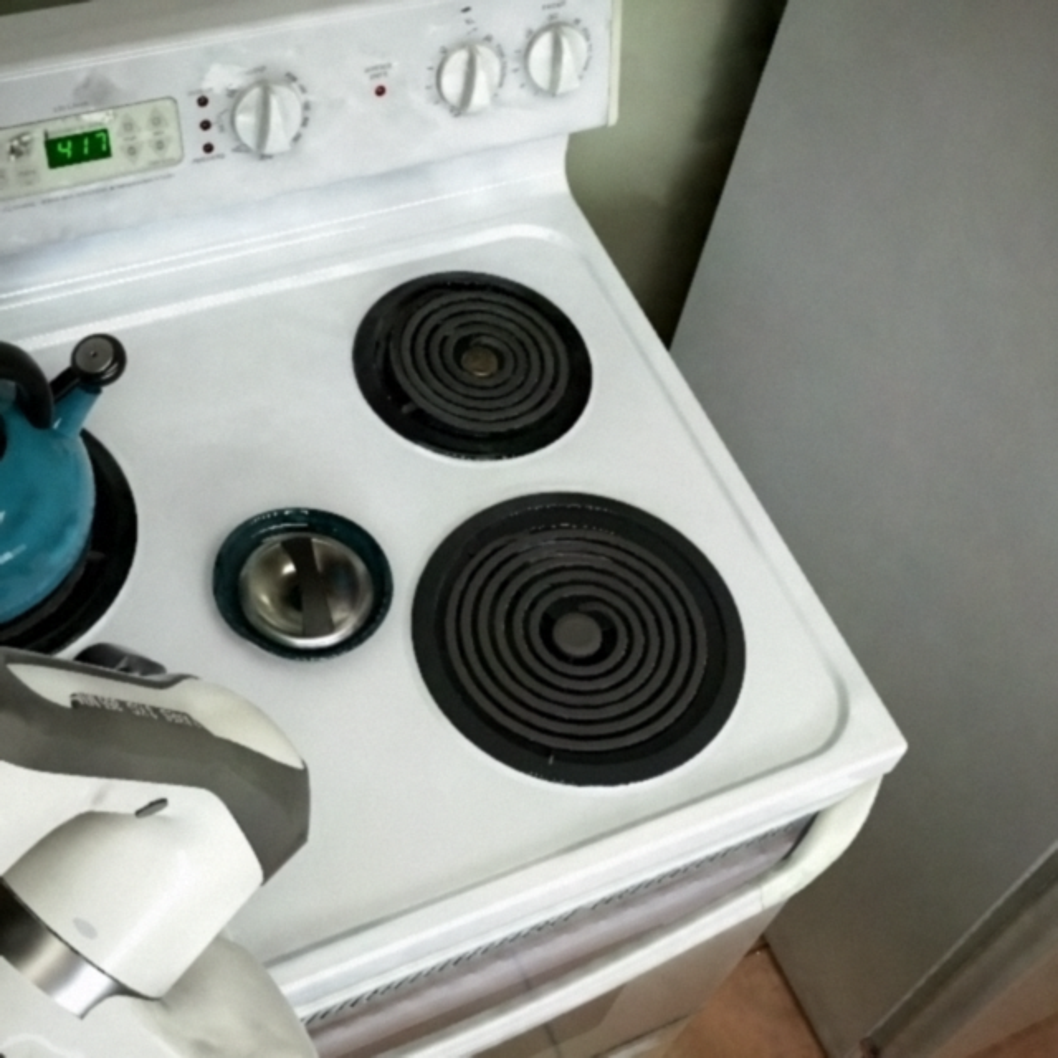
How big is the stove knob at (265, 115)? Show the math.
Real span: about 5.2 cm
Edges: (254, 150), (277, 81)
Span in the image = sqrt((277 - 254)^2 + (150 - 81)^2) = 73 px
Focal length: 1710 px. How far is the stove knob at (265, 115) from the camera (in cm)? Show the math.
Depth = focal length * real span / span in the image = 1710 * 5.2 / 73 = 121.8 cm
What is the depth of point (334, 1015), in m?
1.15
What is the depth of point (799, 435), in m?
1.67
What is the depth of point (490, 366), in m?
1.35
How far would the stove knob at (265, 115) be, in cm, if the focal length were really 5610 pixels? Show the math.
Depth = focal length * real span / span in the image = 5610 * 5.2 / 73 = 399.6 cm
